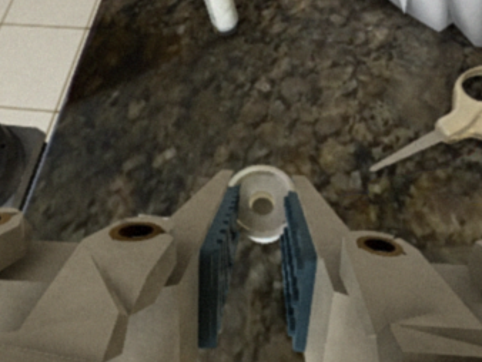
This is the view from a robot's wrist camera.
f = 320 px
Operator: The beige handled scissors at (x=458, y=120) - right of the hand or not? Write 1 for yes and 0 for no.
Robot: 1
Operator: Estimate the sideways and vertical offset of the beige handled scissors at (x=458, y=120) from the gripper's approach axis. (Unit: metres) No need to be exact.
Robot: Right: 0.11 m and up: 0.02 m.
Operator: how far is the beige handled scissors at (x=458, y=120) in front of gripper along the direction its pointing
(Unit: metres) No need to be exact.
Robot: Roughly 0.09 m.
